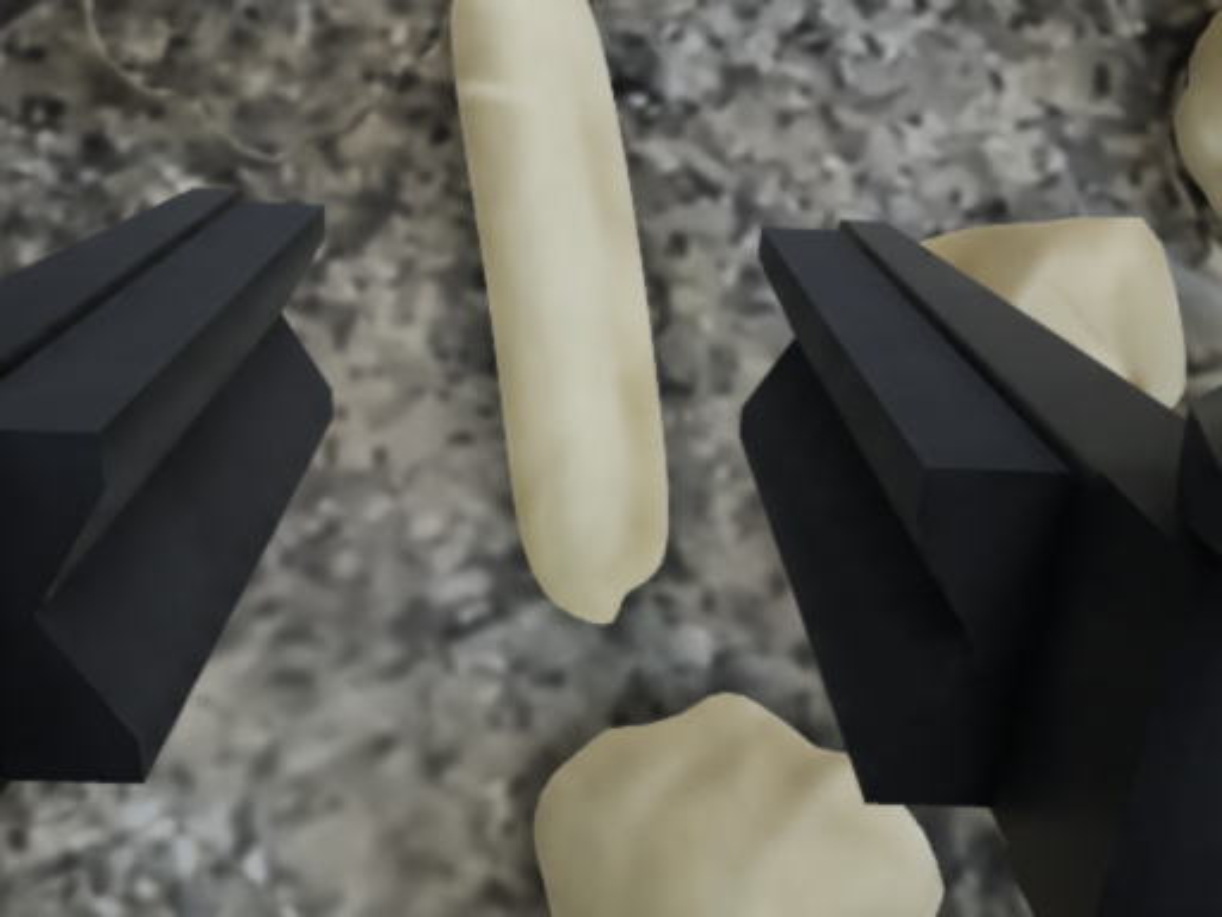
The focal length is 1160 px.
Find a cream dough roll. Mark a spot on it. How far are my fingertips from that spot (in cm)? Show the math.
Where the fingertips would meet: at (541, 322), depth ≈ 11.2 cm
Cream dough roll: at (595, 359), depth ≈ 17.9 cm
Ahead = object depth − fingertip depth = 17.9 − 11.2 = 6.7 cm
Right of the fingertips ≈ 0.4 cm
Down from the fingertips ≈ -0.2 cm
Straight-line distance = √(ahead² + right² + down²) = √(6.7² + 0.4² + (-0.2)²) = 6.7 cm
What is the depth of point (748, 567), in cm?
19.8
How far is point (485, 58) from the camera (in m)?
0.190
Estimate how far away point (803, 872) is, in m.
0.161
